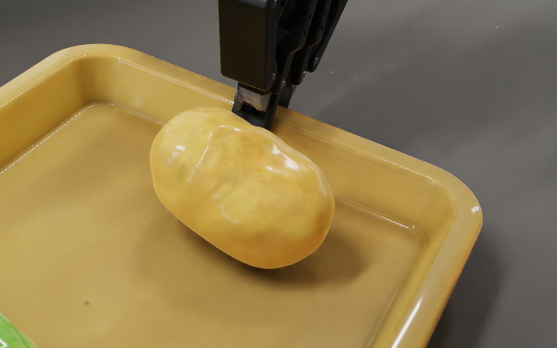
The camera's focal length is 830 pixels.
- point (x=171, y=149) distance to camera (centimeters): 38.4
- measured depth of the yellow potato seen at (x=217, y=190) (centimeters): 37.5
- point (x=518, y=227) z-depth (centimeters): 48.3
